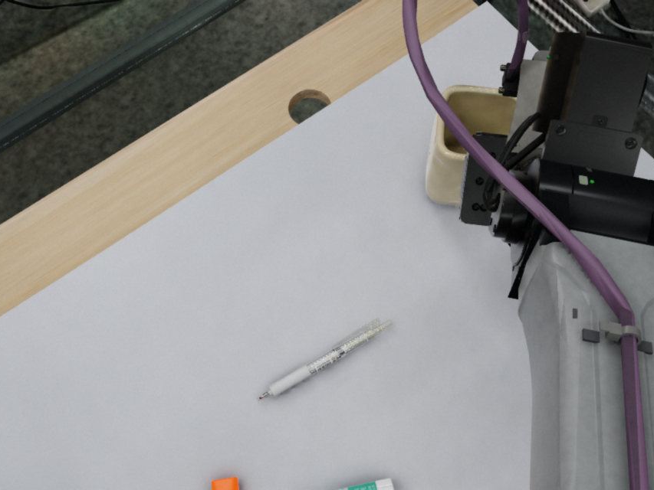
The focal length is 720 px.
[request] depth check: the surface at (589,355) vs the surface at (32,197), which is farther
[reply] the surface at (32,197)
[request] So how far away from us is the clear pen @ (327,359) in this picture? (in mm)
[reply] 681 mm
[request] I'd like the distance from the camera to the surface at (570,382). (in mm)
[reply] 274 mm
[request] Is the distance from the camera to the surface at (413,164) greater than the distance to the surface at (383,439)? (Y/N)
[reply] Y
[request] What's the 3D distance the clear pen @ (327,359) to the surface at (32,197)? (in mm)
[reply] 1036 mm
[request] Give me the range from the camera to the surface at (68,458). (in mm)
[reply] 665 mm
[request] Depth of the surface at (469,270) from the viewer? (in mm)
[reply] 723 mm
